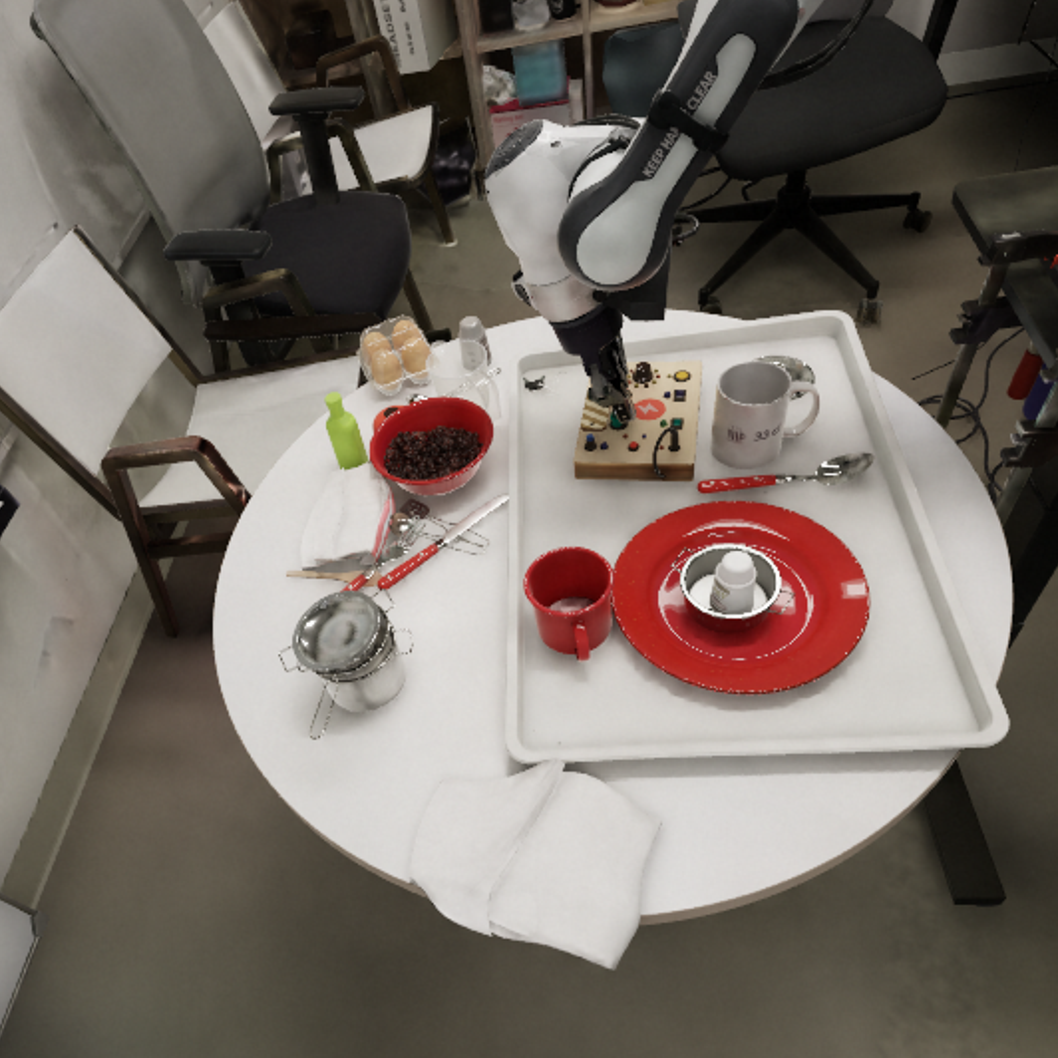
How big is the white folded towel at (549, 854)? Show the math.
True size ≈ 21.3 cm
Opposite edges: (421, 819), (642, 880)
Apparent size = √((642 − 421)² + (880 − 819)²) = 229 px
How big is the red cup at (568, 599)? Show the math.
True size ≈ 11.3 cm
Opposite edges: (568, 547), (568, 654)
Apparent size = 654 − 547 = 107 px
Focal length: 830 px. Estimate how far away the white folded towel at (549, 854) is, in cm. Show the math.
Depth = focal length × true size ÷ apparent size = 830 × 21.3 ÷ 229 = 77.2 cm
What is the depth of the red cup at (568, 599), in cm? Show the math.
Depth = focal length × true size ÷ apparent size = 830 × 11.3 ÷ 107 = 87.7 cm
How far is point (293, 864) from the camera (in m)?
1.619
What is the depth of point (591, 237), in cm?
73.3
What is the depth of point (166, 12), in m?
1.809
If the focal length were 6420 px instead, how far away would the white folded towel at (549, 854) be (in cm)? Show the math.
Depth = focal length × true size ÷ apparent size = 6420 × 21.3 ÷ 229 = 597.1 cm
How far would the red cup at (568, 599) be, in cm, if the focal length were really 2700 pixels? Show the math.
Depth = focal length × true size ÷ apparent size = 2700 × 11.3 ÷ 107 = 285.1 cm
